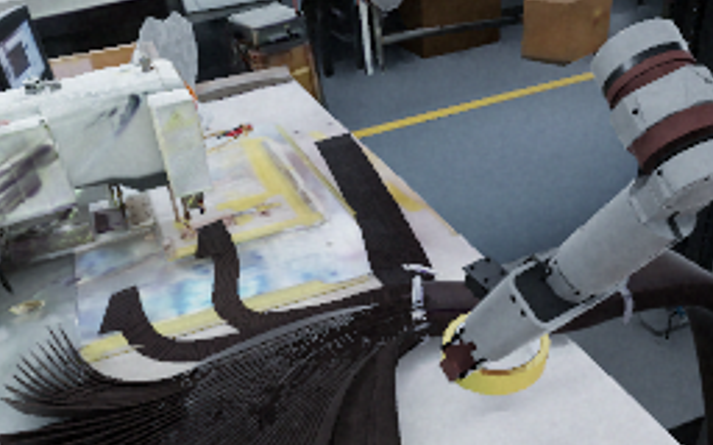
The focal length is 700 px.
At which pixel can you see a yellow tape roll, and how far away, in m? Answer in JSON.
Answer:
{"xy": [486, 379], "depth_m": 0.607}

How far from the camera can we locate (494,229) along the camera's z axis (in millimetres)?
2502

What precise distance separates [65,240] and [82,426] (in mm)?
430

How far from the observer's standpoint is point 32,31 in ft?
3.860

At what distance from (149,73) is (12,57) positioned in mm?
347

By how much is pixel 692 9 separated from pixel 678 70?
0.979 meters

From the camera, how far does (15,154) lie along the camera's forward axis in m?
0.800

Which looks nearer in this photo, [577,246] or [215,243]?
[577,246]

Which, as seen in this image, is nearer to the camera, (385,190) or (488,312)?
(488,312)

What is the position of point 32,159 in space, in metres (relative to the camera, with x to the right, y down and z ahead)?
(-0.384, -0.073, 0.810)

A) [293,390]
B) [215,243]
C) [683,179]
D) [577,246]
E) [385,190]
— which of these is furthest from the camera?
[385,190]

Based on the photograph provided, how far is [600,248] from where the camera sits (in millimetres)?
406

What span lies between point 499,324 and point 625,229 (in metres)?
0.122

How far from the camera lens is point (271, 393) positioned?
2.274 ft

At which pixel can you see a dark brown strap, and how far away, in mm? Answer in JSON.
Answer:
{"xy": [224, 246], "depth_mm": 986}

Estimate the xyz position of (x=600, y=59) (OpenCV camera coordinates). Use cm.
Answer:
(12.9, -8.6, 38.3)

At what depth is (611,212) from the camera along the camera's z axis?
0.395 metres

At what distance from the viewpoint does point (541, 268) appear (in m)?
0.464

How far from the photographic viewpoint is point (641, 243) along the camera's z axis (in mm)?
383
